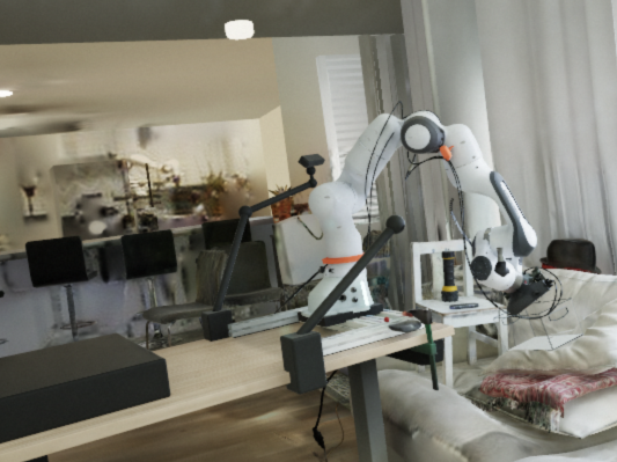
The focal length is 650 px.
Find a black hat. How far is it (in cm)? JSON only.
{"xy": [570, 249], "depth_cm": 252.9}
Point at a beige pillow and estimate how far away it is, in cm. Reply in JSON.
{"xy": [603, 331], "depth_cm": 194.1}
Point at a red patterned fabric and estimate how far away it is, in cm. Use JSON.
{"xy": [546, 389], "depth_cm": 185.8}
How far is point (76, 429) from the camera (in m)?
1.32
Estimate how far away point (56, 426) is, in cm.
133.9
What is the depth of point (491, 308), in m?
2.41
